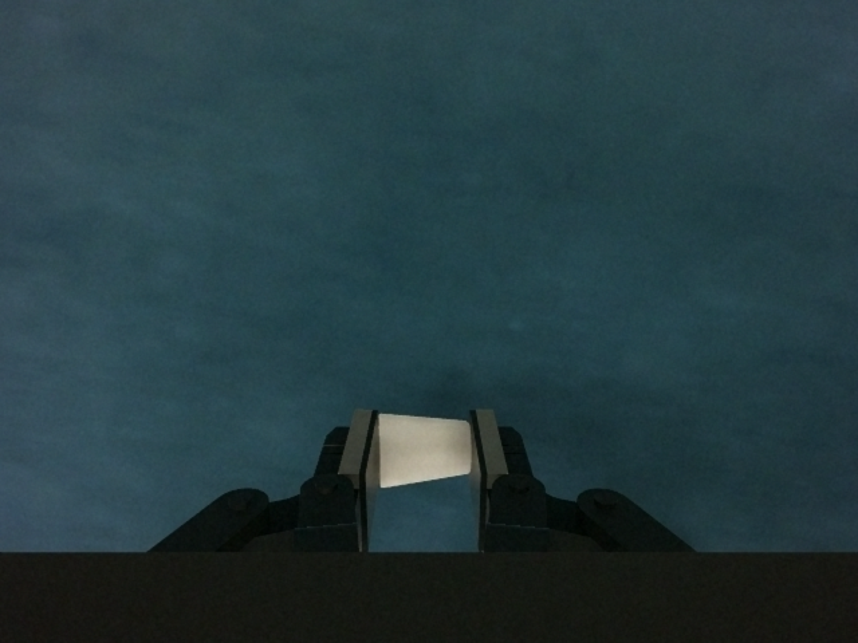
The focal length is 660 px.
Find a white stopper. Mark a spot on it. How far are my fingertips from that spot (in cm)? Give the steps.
Where the fingertips would meet: at (424, 450), depth ≈ 18.8 cm
White stopper: at (431, 444), depth ≈ 18.2 cm
Ahead = object depth − fingertip depth = 18.2 − 18.8 = -0.6 cm
Right of the fingertips ≈ 0.2 cm
Down from the fingertips ≈ -0.3 cm
Distance = √(ahead² + right² + down²) = √((-0.6)² + 0.2² + (-0.3)²) = 0.7 cm
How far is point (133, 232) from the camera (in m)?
0.205
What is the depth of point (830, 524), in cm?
24.0
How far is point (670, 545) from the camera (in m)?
0.129
